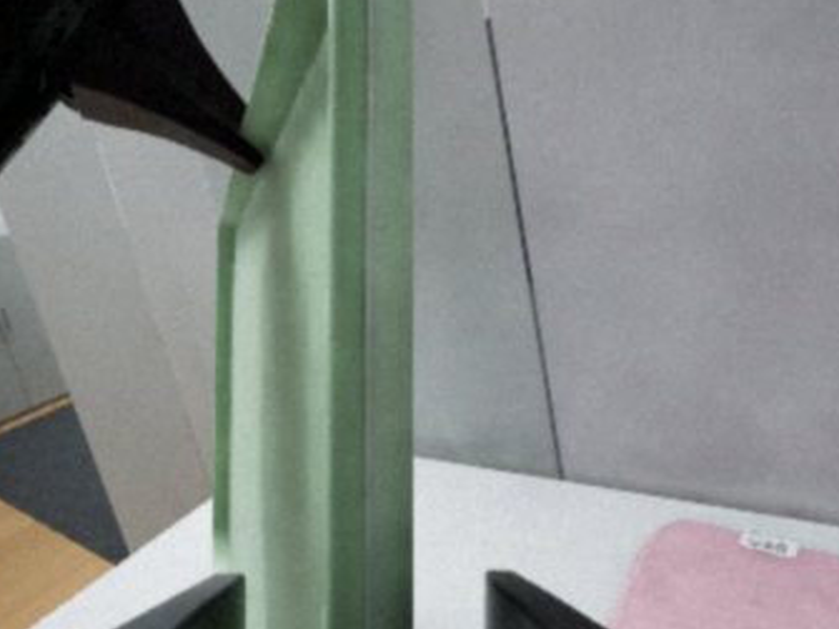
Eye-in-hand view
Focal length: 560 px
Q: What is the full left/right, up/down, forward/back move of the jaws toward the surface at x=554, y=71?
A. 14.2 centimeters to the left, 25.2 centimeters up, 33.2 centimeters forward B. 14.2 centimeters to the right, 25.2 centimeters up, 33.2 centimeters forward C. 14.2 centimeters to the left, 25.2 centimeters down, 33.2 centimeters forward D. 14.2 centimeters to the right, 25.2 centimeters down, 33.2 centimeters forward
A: B. 14.2 centimeters to the right, 25.2 centimeters up, 33.2 centimeters forward
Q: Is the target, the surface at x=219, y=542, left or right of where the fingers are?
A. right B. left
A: B. left
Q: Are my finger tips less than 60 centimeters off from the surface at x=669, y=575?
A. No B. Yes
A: B. Yes
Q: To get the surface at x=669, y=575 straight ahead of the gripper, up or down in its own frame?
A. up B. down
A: B. down
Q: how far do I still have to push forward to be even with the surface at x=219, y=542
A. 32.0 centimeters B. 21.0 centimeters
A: A. 32.0 centimeters
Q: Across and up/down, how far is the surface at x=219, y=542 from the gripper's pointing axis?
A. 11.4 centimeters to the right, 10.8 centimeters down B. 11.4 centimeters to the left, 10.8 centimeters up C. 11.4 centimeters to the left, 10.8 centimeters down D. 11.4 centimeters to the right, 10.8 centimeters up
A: C. 11.4 centimeters to the left, 10.8 centimeters down
